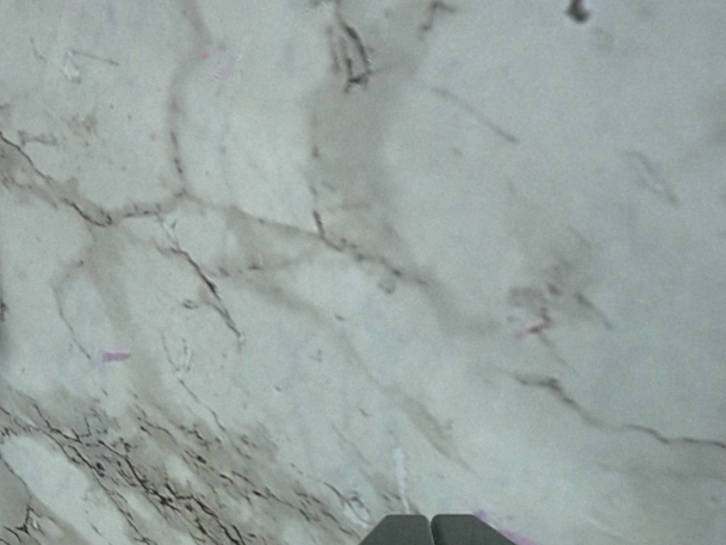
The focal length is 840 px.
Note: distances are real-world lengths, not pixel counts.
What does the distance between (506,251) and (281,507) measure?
3.68 inches

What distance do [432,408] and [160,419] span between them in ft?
0.29

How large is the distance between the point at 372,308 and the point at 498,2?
67 millimetres

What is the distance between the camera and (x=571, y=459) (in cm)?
16.1

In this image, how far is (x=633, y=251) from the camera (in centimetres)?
14.5

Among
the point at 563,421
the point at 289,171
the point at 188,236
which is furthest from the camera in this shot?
the point at 188,236

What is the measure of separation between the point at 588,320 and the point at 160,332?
0.12 m

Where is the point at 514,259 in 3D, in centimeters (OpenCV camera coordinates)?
(2.8, -0.2, 15.8)

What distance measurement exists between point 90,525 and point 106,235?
0.10 m

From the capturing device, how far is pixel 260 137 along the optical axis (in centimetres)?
18.5

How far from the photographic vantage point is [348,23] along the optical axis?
0.17m

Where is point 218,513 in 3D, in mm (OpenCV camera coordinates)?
(-38, 64, 224)

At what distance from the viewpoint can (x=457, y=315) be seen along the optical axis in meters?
0.17

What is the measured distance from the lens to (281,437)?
20.4cm

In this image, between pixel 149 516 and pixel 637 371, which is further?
pixel 149 516

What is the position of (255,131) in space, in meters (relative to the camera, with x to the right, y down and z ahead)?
(-0.024, -0.031, 0.186)

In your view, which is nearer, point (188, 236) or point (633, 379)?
point (633, 379)

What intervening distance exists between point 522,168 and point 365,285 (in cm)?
4.4

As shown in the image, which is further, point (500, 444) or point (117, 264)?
point (117, 264)

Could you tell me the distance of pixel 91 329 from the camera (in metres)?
0.24

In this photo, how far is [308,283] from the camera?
0.615 feet

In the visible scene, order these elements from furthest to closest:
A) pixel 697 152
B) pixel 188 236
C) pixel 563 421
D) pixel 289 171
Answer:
pixel 188 236 > pixel 289 171 > pixel 563 421 > pixel 697 152

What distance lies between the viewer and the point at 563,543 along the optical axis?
0.546ft
